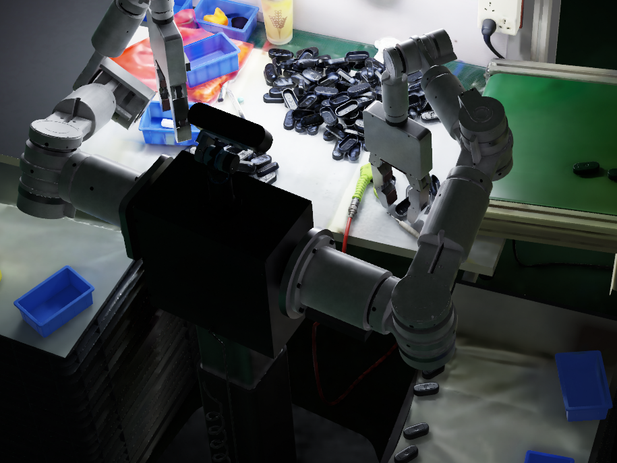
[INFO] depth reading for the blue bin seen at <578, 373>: 11.3 ft.
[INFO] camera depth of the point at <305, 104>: 12.2 ft.
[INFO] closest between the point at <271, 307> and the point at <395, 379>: The point at <271, 307>.
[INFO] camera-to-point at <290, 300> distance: 9.3 ft.
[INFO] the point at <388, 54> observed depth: 10.3 ft.
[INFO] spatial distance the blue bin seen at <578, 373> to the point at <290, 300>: 2.9 ft.
